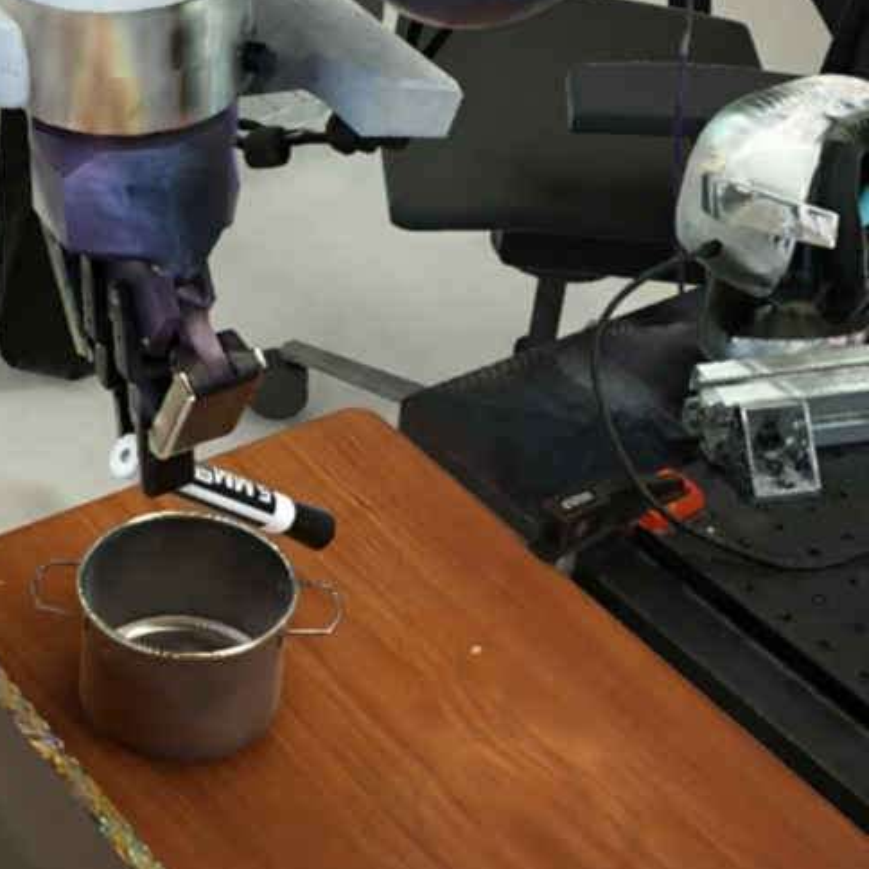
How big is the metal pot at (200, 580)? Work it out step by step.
True size ≈ 11.2 cm
Edge pixels: (143, 515), (255, 739)
Apparent size = √((255 - 143)² + (739 - 515)²) = 250 px
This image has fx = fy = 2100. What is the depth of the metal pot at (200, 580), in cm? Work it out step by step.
Depth = focal length × true size / apparent size = 2100 × 11.2 / 250 = 94.1 cm
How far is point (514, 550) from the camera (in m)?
1.057
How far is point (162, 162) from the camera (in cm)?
71.2
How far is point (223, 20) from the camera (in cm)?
69.1
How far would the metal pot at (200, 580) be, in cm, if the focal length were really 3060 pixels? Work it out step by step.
Depth = focal length × true size / apparent size = 3060 × 11.2 / 250 = 137.1 cm
